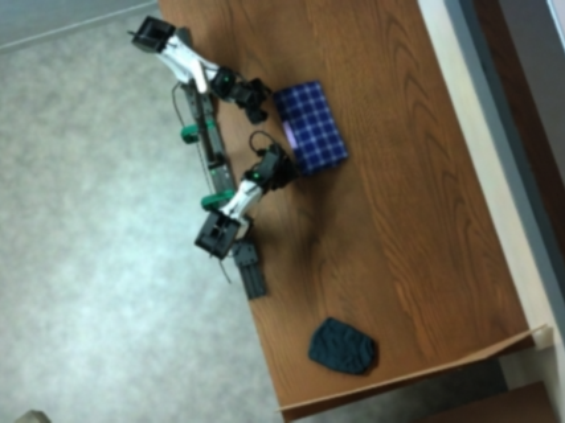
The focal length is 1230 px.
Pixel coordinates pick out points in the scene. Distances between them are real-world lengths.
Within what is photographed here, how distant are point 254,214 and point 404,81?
0.644 metres

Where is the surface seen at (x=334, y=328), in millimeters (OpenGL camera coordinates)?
(158, -358, -3747)

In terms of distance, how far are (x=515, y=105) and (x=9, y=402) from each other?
225.1 centimetres

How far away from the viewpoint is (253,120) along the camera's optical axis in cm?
377.2

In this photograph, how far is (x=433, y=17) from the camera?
3.801 meters

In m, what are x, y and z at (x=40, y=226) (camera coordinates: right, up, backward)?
(-0.909, -0.057, -4.603)

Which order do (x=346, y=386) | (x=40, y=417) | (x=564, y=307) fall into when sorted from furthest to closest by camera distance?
(x=40, y=417) > (x=346, y=386) > (x=564, y=307)

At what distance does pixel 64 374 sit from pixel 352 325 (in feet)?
4.179

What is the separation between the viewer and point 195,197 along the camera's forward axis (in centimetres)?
461.3

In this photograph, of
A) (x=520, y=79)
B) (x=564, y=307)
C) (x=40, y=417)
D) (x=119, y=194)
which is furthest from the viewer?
(x=119, y=194)

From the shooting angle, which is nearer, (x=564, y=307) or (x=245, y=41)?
(x=564, y=307)

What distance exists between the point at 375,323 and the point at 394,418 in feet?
2.618

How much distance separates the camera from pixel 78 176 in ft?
15.210

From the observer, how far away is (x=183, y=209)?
4.605 meters

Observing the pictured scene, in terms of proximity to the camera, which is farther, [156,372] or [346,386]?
[156,372]

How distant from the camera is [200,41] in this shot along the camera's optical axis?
3.951 meters

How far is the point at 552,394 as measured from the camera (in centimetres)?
373.6

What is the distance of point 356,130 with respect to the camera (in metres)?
3.888

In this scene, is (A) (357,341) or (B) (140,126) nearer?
(A) (357,341)

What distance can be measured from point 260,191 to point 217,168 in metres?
0.359

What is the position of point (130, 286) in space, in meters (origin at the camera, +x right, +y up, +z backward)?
(-0.566, -0.278, -4.556)

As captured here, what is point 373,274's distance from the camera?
3.803m

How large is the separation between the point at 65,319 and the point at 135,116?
809mm
